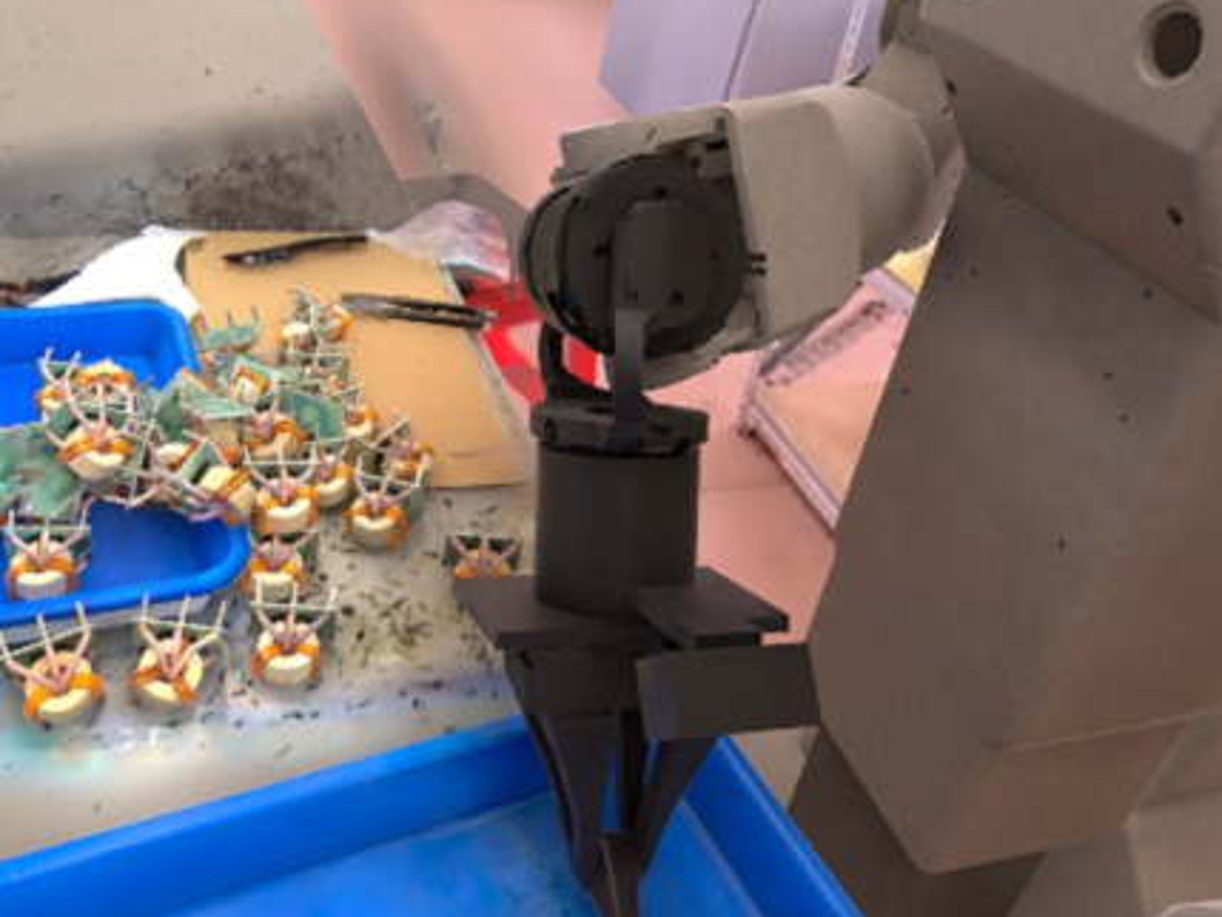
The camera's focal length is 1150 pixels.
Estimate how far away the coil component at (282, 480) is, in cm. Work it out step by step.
True size ≈ 4.2 cm
Edge pixels: (280, 447), (287, 532)
Size in the image = √((287 - 280)² + (532 - 447)²) = 85 px
Depth = focal length × true size / size in the image = 1150 × 4.2 / 85 = 56.8 cm
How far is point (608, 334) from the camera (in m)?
0.366
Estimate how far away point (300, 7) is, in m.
1.368
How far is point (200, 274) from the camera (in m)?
0.774
